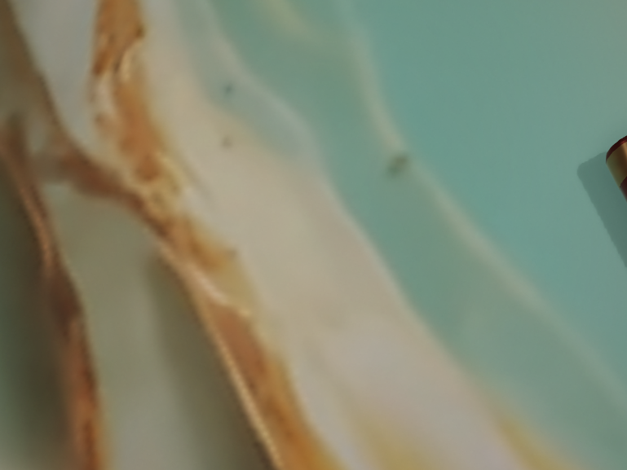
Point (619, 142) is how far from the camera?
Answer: From the lens, point (619, 142) is about 24.1 cm away.
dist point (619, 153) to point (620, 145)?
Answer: The distance separating point (619, 153) and point (620, 145) is roughly 0.2 cm.
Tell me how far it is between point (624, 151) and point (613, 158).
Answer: Taking depth into account, point (624, 151) and point (613, 158) are 0.3 cm apart.
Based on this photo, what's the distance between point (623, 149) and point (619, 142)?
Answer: The distance of point (623, 149) from point (619, 142) is about 0.2 cm.
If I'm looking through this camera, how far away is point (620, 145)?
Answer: Along the camera's viewing axis, point (620, 145) is 24.0 cm out.
